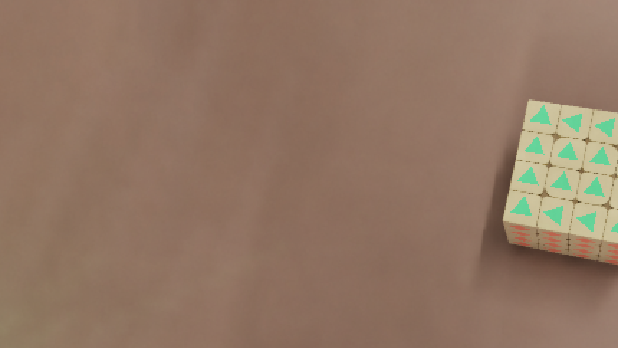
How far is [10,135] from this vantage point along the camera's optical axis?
23.10 inches

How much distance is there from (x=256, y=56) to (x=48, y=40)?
0.462 ft

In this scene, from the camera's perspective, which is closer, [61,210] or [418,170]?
[418,170]

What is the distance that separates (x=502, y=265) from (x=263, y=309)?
0.429 ft

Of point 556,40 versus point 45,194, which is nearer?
point 556,40

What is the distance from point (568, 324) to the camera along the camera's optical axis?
1.562ft

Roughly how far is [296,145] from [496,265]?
0.130 meters

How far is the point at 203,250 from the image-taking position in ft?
1.756

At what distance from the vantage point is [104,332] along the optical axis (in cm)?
53.8

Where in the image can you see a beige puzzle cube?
(559, 177)

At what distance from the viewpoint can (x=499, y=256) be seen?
493 mm

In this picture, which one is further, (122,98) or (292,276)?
(122,98)

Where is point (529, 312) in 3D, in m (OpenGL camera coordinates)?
(0.112, -0.071, -0.482)

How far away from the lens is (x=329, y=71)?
0.543 meters

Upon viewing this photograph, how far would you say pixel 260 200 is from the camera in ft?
1.752

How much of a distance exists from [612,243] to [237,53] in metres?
0.246

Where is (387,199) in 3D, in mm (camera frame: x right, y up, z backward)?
(43, -14, -516)

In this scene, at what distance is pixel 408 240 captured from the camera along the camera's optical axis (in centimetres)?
50.7
